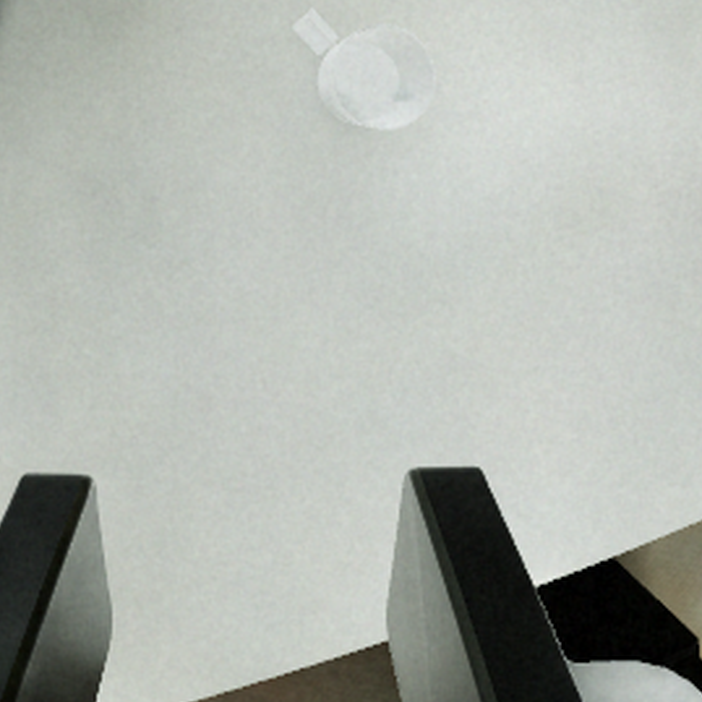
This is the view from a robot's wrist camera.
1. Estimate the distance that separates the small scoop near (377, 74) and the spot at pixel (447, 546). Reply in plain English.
24 centimetres
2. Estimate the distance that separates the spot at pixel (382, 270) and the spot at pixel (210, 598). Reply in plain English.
14 centimetres
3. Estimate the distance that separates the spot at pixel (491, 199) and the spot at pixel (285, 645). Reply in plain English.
19 centimetres
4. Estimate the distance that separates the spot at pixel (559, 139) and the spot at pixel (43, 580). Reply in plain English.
29 centimetres
